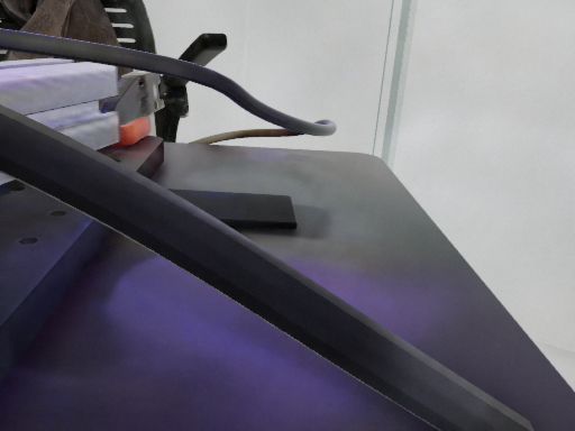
Between the point at (x=10, y=95) and the point at (x=33, y=124), which is at greater depth?
the point at (x=10, y=95)
Estimate the distance that separates the loose cord @ (x=227, y=271) and the point at (x=228, y=352). (Unit: mm)
~56 mm
Please compare the point at (x=60, y=149) and the point at (x=143, y=8) and say which is nearer to the camera.
the point at (x=60, y=149)
How much farther than the loose cord @ (x=227, y=271) is the point at (x=478, y=327) from the camera? (Unit: mm)
~69 mm
Range to the point at (x=228, y=352)? (Unit: mm)
~140 mm
What's the straight distance from the point at (x=83, y=329) over to the point at (x=143, y=8)? (Unit: mm)
~918 mm
What's the distance from my viewpoint to the point at (x=83, y=329)? (Unit: mm)
~146 mm
For the log: distance between the point at (x=33, y=124) and the point at (x=10, y=95)? (Unit: mm)
~124 mm
